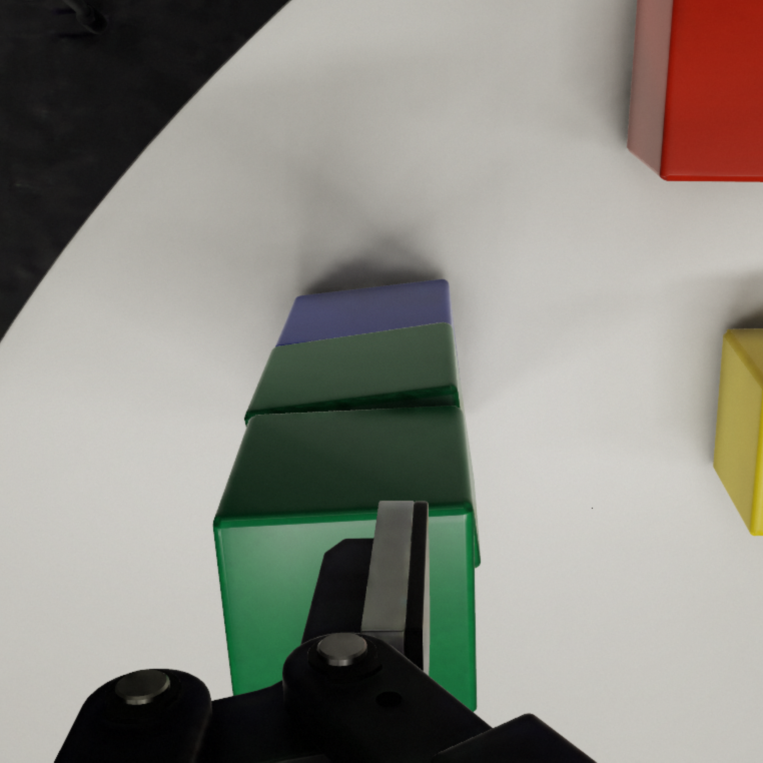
- The spot at pixel (56, 458): still ahead of the fingertips after they advance 30 centimeters in the direction they face?
A. No
B. Yes
- A
- how far to the spot at pixel (267, 518) from the fingertips
A. 12.3 centimeters
B. 3.5 centimeters
C. 5.3 centimeters
D. 8.1 centimeters
- D
- Which way, and how far, should the hand shift sideways to be centered on the spot at pixel (56, 458)?
A. 16.6 centimeters left
B. 16.6 centimeters right
- A
- does the gripper need to shift left to line up with the spot at pixel (152, 440)
A. No
B. Yes
- B
